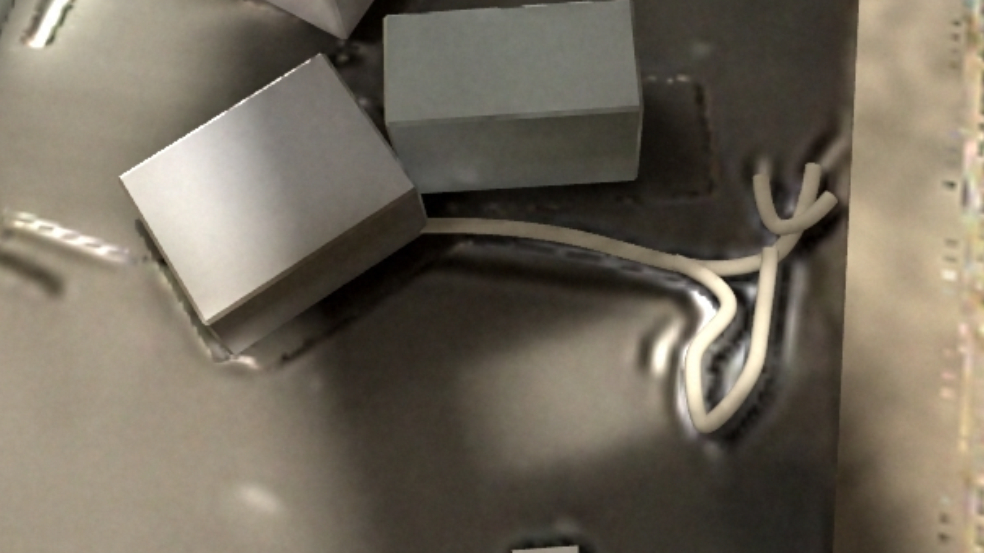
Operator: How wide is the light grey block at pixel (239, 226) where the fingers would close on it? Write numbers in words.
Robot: Four centimetres.
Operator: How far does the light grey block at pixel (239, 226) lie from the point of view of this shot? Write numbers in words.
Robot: Twenty-one centimetres.
